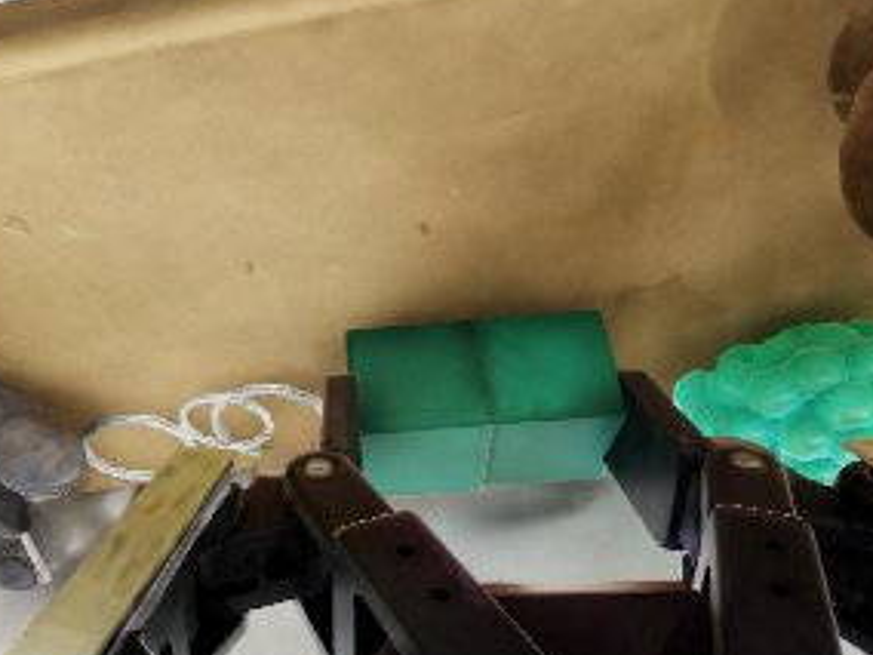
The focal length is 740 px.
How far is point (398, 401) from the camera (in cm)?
15.8
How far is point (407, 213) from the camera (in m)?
0.145
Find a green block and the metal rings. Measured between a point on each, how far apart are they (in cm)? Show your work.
Green block: pixel (539, 367), depth: about 16.1 cm
Metal rings: pixel (278, 389), depth: about 18.5 cm
Gap across the image: about 6.0 cm
Depth gap = 18.5 - 16.1 = 2.4 cm
Straight-line distance = sqrt(gap across the image^2 + depth gap^2) = sqrt(6.0^2 + 2.4^2) = 6.5 cm
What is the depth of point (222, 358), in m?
0.177
